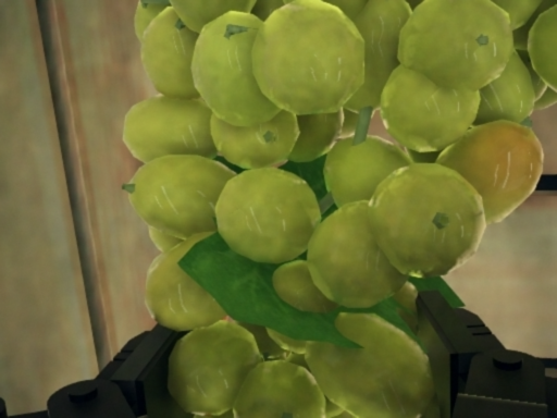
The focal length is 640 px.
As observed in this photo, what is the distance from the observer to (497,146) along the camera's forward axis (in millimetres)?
120

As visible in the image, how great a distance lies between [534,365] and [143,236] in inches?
6.31

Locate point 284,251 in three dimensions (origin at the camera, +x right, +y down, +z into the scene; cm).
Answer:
(0.1, 0.8, 12.1)

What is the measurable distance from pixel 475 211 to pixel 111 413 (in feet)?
0.21

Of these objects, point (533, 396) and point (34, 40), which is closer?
point (533, 396)

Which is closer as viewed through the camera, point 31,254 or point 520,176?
point 520,176

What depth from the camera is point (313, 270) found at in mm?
117

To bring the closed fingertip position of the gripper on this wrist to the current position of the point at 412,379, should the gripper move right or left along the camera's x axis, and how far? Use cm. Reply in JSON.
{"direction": "right", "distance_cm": 1.7}

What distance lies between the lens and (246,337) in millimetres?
136

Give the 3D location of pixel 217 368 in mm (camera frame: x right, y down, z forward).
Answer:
(-12, 31, 125)

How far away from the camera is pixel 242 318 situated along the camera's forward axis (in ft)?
0.37

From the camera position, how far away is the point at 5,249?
162 millimetres

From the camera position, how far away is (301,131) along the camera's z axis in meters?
0.14

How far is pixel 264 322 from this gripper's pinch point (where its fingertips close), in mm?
41

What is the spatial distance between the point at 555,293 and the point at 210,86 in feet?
0.58

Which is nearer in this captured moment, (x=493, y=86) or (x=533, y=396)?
(x=533, y=396)

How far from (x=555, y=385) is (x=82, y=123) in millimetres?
149

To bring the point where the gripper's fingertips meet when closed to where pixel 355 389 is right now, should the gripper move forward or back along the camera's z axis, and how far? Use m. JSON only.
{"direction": "back", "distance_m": 0.041}

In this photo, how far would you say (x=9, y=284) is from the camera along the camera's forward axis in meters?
0.16

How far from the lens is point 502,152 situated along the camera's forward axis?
119 millimetres

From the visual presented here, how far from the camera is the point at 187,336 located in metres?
0.13

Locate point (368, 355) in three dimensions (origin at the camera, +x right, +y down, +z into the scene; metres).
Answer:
(0.016, 0.026, 0.113)

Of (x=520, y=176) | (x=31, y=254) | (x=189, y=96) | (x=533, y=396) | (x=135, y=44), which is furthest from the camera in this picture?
(x=135, y=44)

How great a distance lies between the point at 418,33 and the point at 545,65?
3.3 centimetres

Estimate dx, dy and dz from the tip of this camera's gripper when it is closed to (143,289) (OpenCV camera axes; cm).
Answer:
(-5.6, -0.2, 8.5)

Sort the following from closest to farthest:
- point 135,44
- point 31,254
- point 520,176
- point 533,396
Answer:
point 533,396 → point 520,176 → point 31,254 → point 135,44

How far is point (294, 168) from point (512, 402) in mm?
87
